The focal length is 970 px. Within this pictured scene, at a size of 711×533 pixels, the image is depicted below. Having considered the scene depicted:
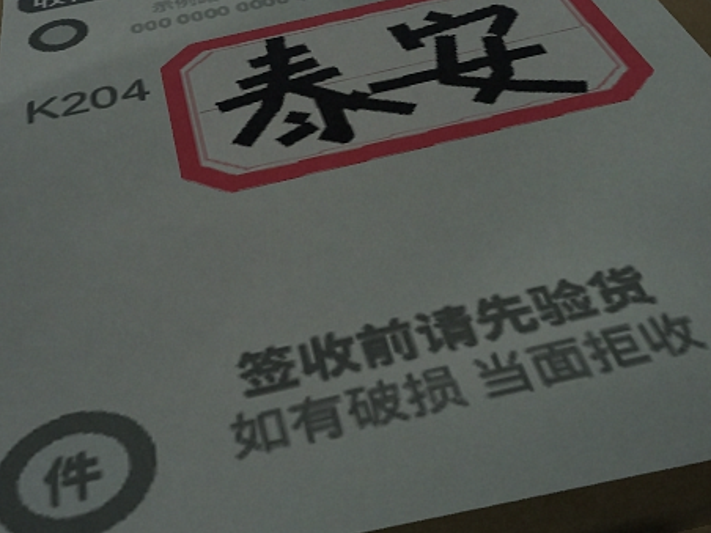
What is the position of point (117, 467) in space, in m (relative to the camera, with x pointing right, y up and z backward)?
(-0.017, -0.014, -0.068)

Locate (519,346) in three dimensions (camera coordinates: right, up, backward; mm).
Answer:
(12, -6, -73)

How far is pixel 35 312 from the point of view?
0.264 feet

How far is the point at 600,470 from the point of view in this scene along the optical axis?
0.07 metres

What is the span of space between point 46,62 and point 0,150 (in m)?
0.02

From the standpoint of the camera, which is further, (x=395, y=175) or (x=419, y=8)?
(x=419, y=8)

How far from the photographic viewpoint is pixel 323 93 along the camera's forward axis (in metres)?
0.10

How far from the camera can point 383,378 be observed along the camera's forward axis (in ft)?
0.24

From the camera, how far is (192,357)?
0.246 ft

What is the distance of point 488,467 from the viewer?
66 mm

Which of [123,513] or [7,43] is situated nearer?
[123,513]

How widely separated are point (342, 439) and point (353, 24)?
5.6cm

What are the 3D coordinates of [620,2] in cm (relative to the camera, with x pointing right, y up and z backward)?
(2.9, 2.9, -10.6)

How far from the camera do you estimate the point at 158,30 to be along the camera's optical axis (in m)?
0.11

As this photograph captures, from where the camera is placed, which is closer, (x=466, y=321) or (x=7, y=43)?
(x=466, y=321)

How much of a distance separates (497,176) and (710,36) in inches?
1.23

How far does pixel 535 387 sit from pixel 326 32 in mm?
54

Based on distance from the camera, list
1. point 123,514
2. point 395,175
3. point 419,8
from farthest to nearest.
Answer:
point 419,8 > point 395,175 > point 123,514

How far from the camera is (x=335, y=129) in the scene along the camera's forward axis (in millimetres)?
94

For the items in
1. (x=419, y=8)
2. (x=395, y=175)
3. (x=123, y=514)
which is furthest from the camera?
(x=419, y=8)

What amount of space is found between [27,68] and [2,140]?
0.045ft

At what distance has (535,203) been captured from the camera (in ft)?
0.28
